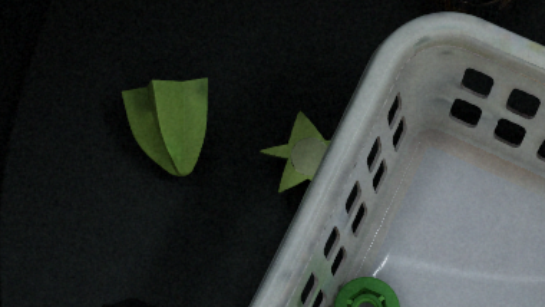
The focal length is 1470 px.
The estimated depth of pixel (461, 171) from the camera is 80.2 centimeters.
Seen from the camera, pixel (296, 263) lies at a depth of 68.1 centimeters.
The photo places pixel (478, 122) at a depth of 78.1 centimeters.
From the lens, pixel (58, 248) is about 80.1 centimeters away.
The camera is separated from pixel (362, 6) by 83.4 centimeters.
